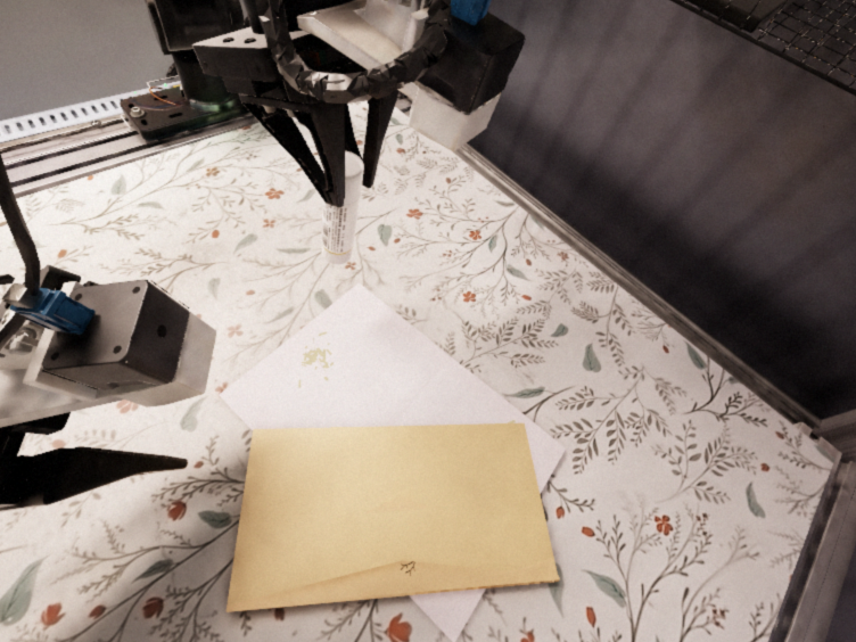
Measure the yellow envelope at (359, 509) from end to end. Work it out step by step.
True size ≈ 22.1 cm
Opposite edges: (239, 520), (539, 493)
Size in pixels = sqrt((539 - 239)^2 + (520 - 493)^2) = 301 px
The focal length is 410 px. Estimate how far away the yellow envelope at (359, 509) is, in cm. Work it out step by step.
Distance = focal length * true size / size in pixels = 410 * 22.1 / 301 = 30.1 cm
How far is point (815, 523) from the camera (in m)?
0.36
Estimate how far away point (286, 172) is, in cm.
49.4
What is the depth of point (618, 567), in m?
0.30
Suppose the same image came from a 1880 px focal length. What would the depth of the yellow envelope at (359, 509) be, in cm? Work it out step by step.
Distance = focal length * true size / size in pixels = 1880 * 22.1 / 301 = 138.0 cm
